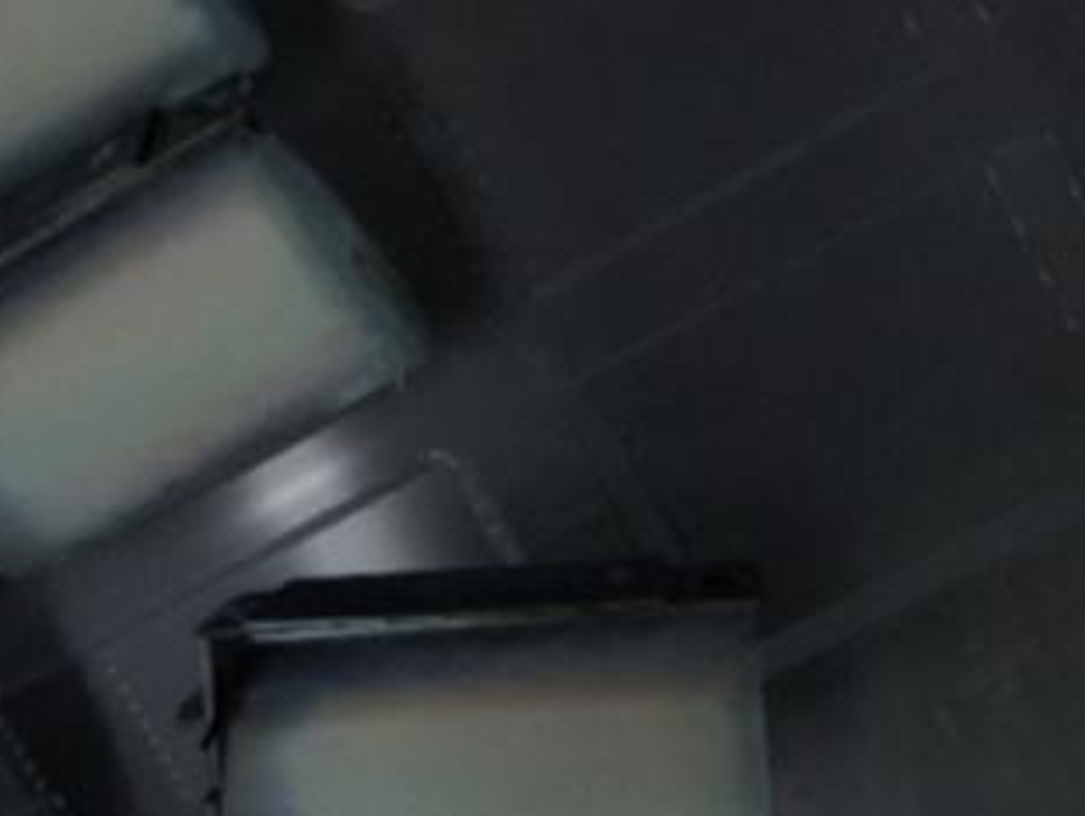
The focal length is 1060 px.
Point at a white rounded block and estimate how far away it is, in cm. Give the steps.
Location: (488, 807)
Opposite edges: (210, 777), (765, 751)
Size in the image = √((765 − 210)² + (777 − 751)²) = 556 px
Real size ≈ 6.8 cm
Depth = focal length × real size ÷ size in the image = 1060 × 6.8 ÷ 556 = 13.0 cm
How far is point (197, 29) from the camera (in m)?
0.143
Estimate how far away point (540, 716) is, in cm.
13.1
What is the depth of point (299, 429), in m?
0.154
